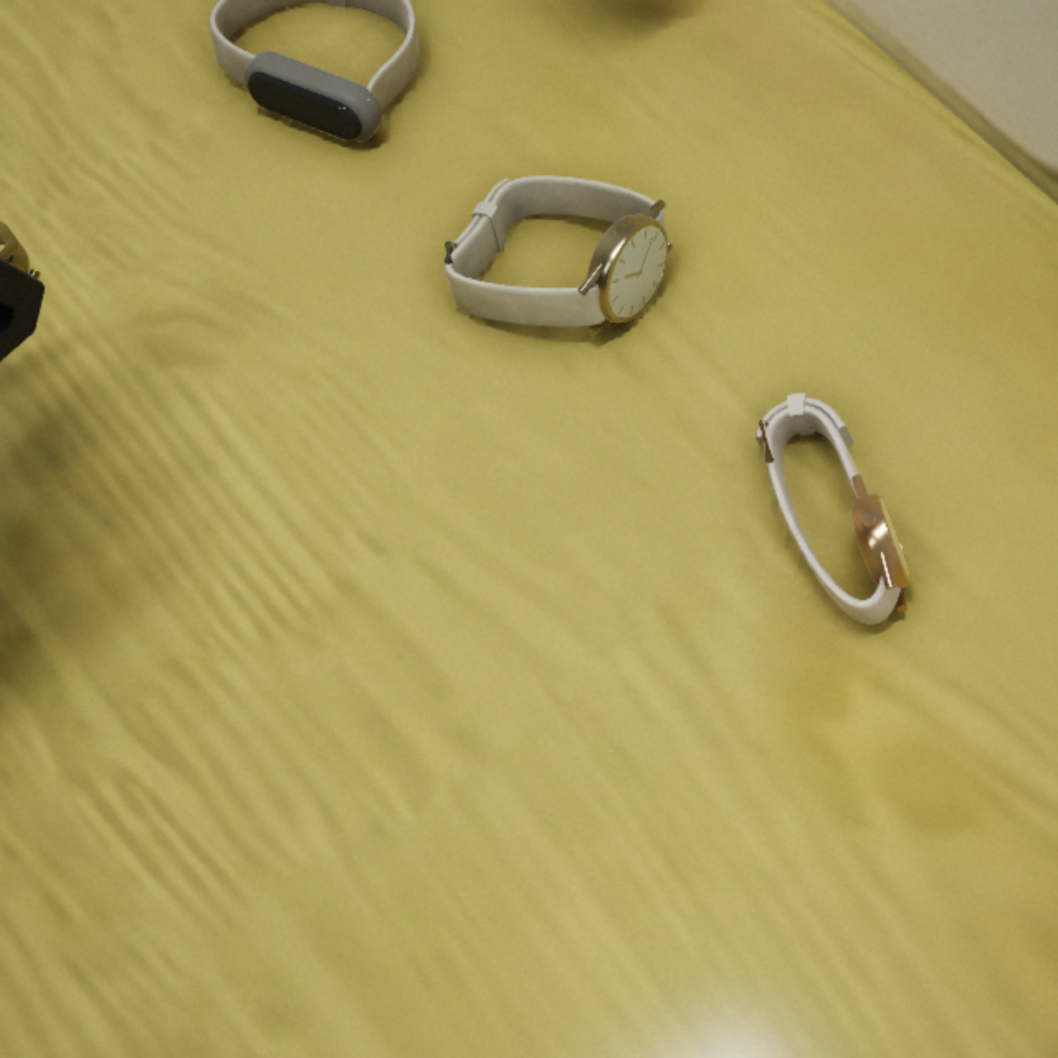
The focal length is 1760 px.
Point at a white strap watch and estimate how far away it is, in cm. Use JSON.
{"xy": [617, 257], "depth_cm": 51.2}
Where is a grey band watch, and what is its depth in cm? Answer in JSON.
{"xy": [285, 96], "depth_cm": 57.2}
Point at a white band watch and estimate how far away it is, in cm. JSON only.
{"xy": [865, 509], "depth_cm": 47.0}
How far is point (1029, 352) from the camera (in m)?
0.526
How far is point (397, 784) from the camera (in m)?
0.461
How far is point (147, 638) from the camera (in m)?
0.486
